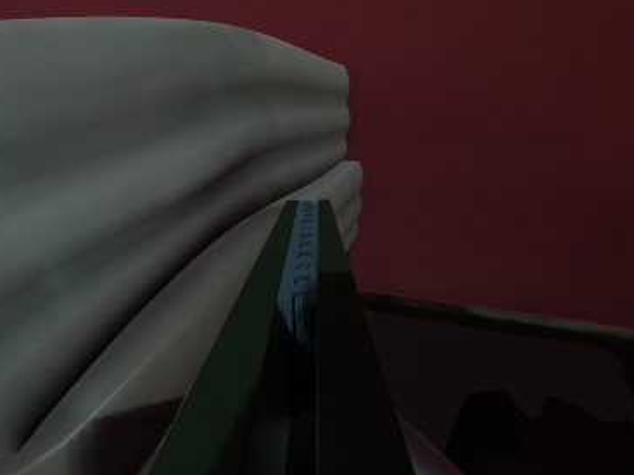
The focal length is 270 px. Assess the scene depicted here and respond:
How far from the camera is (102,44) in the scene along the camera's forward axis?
74 millimetres

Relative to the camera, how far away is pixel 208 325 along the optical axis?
0.096m

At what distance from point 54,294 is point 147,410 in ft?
0.137

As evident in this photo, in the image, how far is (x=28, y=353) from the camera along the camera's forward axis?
0.202ft

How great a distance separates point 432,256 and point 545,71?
0.753ft

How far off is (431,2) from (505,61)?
91 mm

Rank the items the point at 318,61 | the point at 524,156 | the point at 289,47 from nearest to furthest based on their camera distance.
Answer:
1. the point at 289,47
2. the point at 318,61
3. the point at 524,156

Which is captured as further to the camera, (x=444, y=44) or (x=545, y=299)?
(x=545, y=299)

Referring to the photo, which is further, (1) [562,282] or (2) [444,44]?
(1) [562,282]

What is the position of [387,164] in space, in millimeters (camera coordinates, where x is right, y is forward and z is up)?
(90, 341, 90)

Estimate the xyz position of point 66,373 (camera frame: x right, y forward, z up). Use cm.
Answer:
(-6.2, 7.0, -3.4)

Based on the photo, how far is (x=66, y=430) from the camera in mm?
69

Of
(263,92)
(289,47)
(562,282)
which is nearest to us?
(263,92)

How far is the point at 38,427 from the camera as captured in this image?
7.0cm

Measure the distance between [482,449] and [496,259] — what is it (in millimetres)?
224

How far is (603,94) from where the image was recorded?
257 mm

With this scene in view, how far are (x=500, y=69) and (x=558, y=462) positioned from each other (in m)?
0.357

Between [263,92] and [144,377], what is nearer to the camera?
[144,377]

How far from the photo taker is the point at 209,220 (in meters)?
0.108

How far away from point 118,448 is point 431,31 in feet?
1.197

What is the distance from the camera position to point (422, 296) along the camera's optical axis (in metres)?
0.422

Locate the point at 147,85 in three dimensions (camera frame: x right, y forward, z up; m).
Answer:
(-0.049, 0.082, 0.044)

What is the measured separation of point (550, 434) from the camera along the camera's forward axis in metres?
0.241
